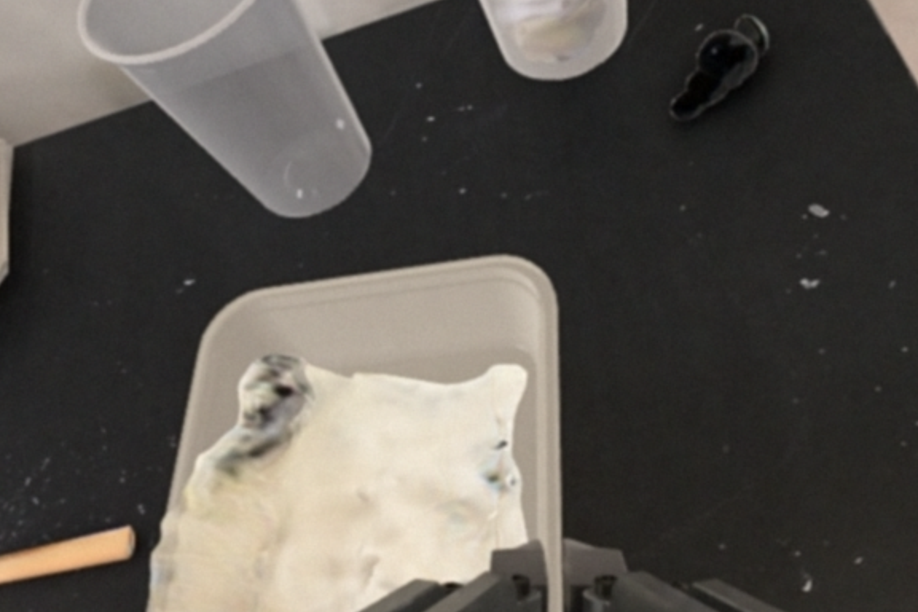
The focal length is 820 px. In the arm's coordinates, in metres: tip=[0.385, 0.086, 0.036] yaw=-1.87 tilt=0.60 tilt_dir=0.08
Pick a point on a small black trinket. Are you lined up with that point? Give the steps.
Small black trinket: at (727, 48)
Going straight down, the gripper lands at: (587, 597)
Offset right in the image ≈ 0.071 m
Offset up in the image ≈ 0.228 m
Image right, in the arm's axes = (cos(yaw), sin(yaw)) = (cos(-1.87), sin(-1.87)) = (-0.295, -0.956)
Image up, in the arm's axes = (-sin(yaw), cos(yaw)) = (0.956, -0.295)
Move = offset right × image right + offset up × image up = 0.071 × (-0.295, -0.956) + 0.228 × (0.956, -0.295) = (0.197, -0.135) m
Target = tip + move = (0.385, 0.086) + (0.197, -0.135) = (0.582, -0.049) m
Length of the move = √(0.197² + (-0.135)²) = 0.239 m
Lined up (within 0.02 m)? 0.239 ≥ 0.02, so no
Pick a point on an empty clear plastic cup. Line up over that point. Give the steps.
Empty clear plastic cup: at (190, 5)
Going straight down, the gripper lands at: (587, 597)
Offset right in the image ≈ -0.154 m
Offset up in the image ≈ 0.245 m
Image right, in the arm's axes = (cos(yaw), sin(yaw)) = (cos(-1.87), sin(-1.87)) = (-0.295, -0.956)
Image up, in the arm's axes = (-sin(yaw), cos(yaw)) = (0.956, -0.295)
Move = offset right × image right + offset up × image up = -0.154 × (-0.295, -0.956) + 0.245 × (0.956, -0.295) = (0.280, 0.075) m
Target = tip + move = (0.385, 0.086) + (0.280, 0.075) = (0.665, 0.161) m
Length of the move = √(0.280² + 0.075²) = 0.290 m
Lined up before moving (within 0.02 m)? 0.290 ≥ 0.02, so no
